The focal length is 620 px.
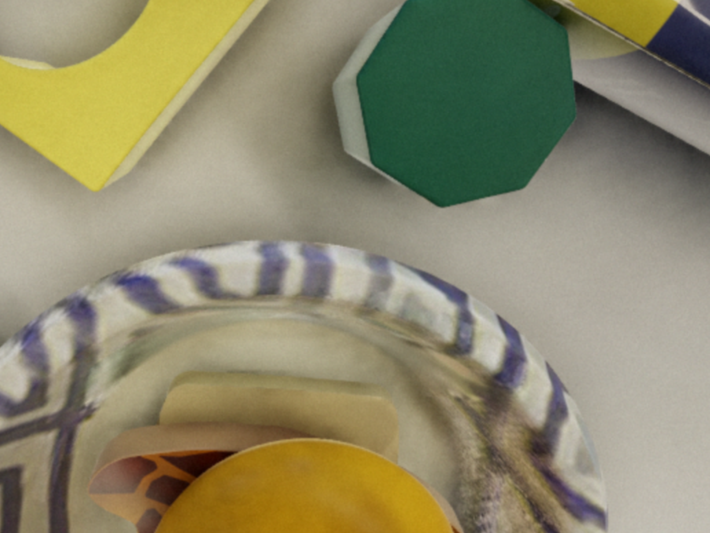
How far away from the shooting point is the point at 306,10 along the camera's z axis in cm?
13.8

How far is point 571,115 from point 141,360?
0.107 meters

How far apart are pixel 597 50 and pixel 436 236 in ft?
0.191

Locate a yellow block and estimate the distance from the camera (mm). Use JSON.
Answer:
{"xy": [102, 119], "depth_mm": 110}

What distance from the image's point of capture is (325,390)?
0.155m

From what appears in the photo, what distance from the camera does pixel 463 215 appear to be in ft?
0.519

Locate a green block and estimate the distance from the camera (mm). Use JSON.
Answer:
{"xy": [431, 81], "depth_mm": 107}

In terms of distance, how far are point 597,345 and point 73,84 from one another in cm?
14.5

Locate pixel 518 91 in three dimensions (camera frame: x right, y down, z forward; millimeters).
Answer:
(28, -31, 110)

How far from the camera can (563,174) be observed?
159 mm

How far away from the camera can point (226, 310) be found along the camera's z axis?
131mm

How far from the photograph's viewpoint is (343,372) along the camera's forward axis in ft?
0.535

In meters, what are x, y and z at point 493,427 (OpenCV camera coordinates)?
(0.031, 0.037, 0.150)

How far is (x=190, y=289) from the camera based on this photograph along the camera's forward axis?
11.3 centimetres

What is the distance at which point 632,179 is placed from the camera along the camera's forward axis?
0.534ft
